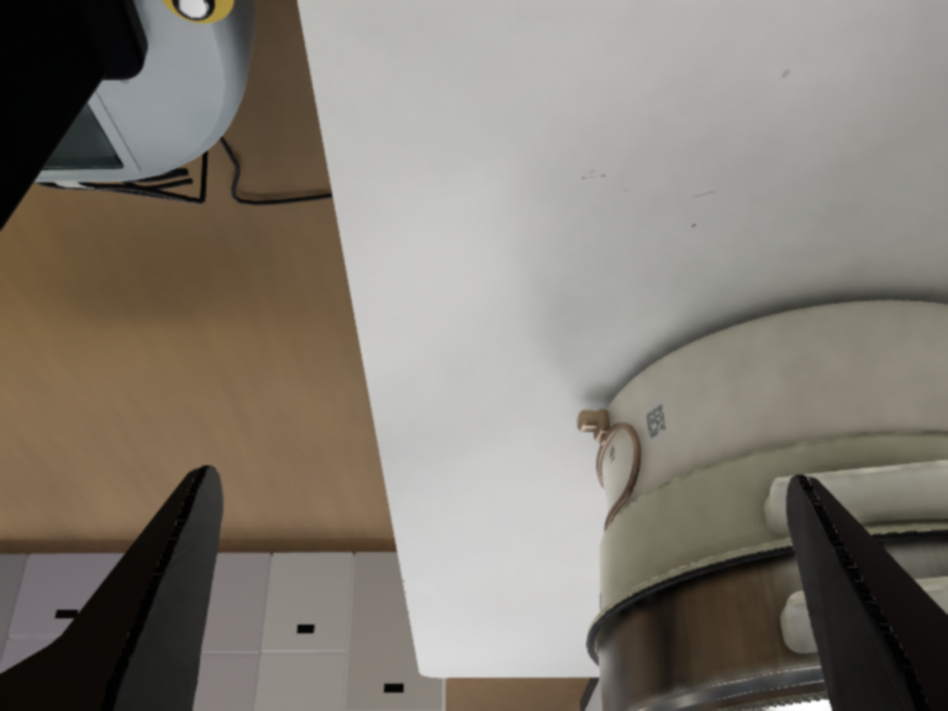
tool tip to the spot at (802, 312), distance please -> approx 17.3 in
Should you shift left or right to be lined up with the spot at (918, 30)? -> Right, as far as I can tell.
Quick one: fingertip distance to the spot at (877, 457)? -> The fingertips are 15.7 in from the spot at (877, 457).
How far forward of the tool tip is the spot at (918, 30), along the tool axis? -> The spot at (918, 30): 11.4 in.
